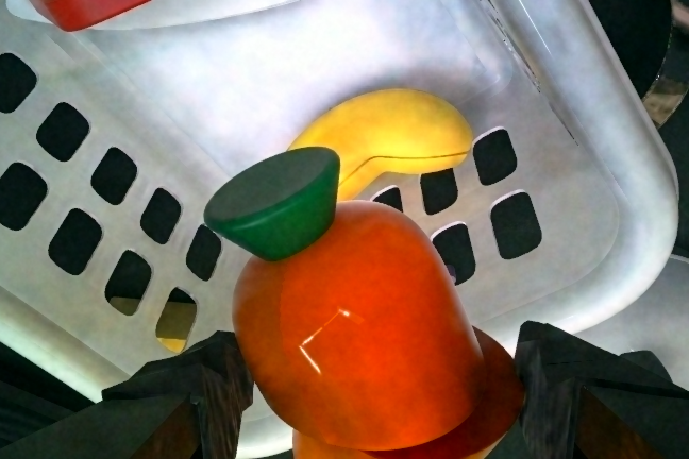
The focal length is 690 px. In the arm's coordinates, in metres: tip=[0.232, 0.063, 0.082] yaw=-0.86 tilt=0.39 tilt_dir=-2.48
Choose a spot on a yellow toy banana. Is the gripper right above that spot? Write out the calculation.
Yellow toy banana: pixel (369, 133)
Spot straight below the gripper: (380, 318)
Error right in the image ≈ -0.003 m
Error up in the image ≈ -0.041 m, ignoring height (the point only appears above the landing spot because of the viewpoint)
Image right, in the arm's axes = (cos(yaw), sin(yaw)) = (cos(-0.86), sin(-0.86)) = (0.652, -0.758)
Image up, in the arm's axes = (-sin(yaw), cos(yaw)) = (0.758, 0.652)
Move = error right × image right + error up × image up = -0.003 × (0.652, -0.758) + (-0.041) × (0.758, 0.652) = (-0.033, -0.024) m
Target = tip + move = (0.232, 0.063) + (-0.033, -0.024) = (0.199, 0.039) m
Length of the move = √((-0.033)² + (-0.024)²) = 0.041 m
Lined up (within 0.02 m)? 0.041 ≥ 0.02, so no
